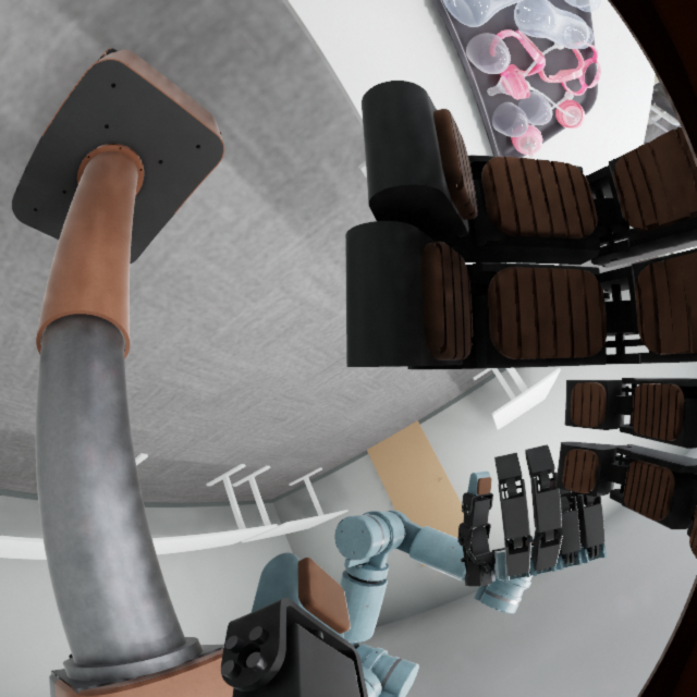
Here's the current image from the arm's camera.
How far is it from the clear dome cap at x=504, y=123 over to the pink collar ring at x=573, y=114 in inches? 7.6 in
Work out whether the clear dome cap at x=504, y=123 or the point at x=335, y=658 is the more distant one. The clear dome cap at x=504, y=123
If I drew a straight line from the pink bottle handle at x=570, y=75 to the point at x=635, y=322, how long would it be in inches? 24.5 in
Next: the point at x=186, y=662 or the pink collar ring at x=573, y=114, which is closer to the camera? The point at x=186, y=662
How big is the depth gap between the pink bottle handle at x=570, y=75 and the point at x=521, y=305 in inches? 12.2 in
From the camera's point of view, is the point at x=97, y=455 or the point at x=283, y=575 farther away? The point at x=97, y=455
